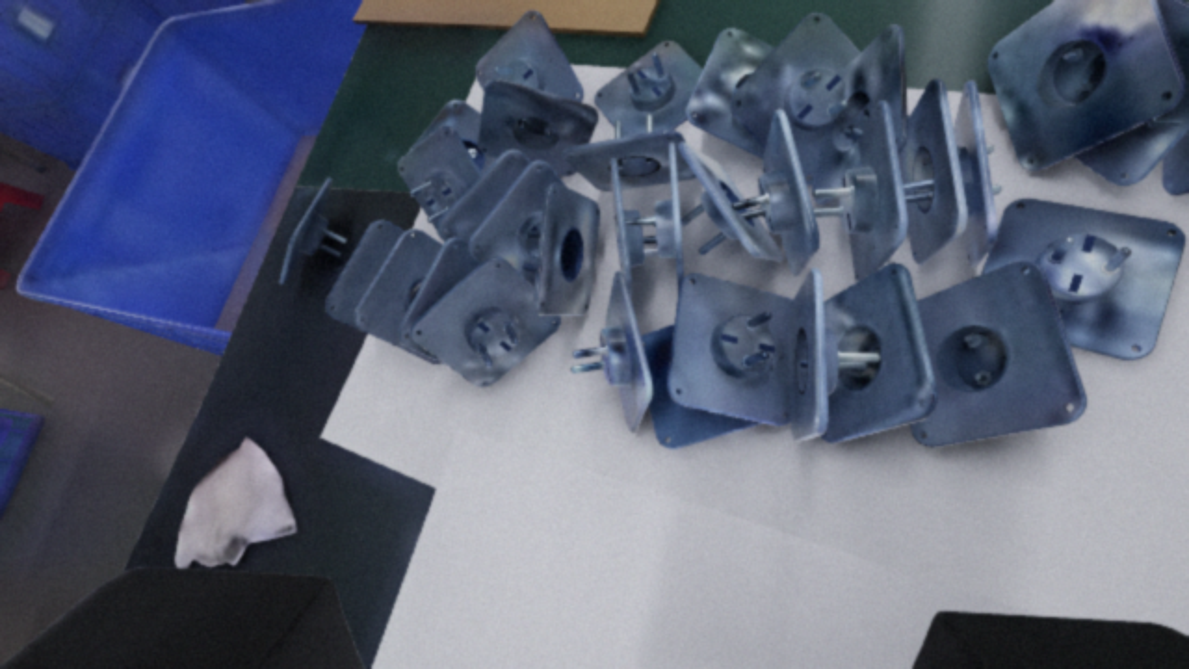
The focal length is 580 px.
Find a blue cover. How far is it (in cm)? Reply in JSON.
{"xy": [747, 363], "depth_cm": 26.0}
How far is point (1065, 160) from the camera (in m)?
0.271
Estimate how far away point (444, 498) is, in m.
0.331
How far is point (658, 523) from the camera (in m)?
0.283
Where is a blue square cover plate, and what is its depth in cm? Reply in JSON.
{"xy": [634, 396], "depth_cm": 27.4}
